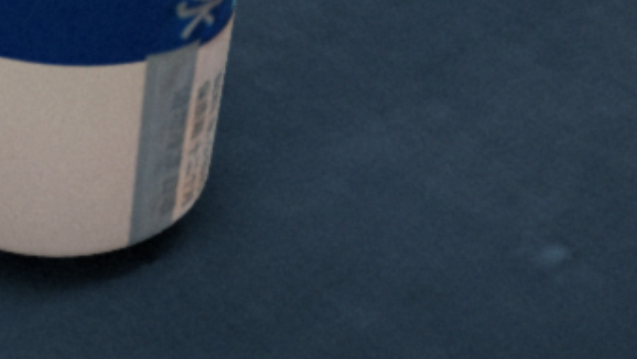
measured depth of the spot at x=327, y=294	7.6 in
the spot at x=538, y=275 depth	8.3 in
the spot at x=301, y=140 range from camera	9.2 in
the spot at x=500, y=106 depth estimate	10.5 in
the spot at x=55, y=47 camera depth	5.6 in
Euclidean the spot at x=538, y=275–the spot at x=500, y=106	2.8 in
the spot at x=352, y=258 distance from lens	8.0 in
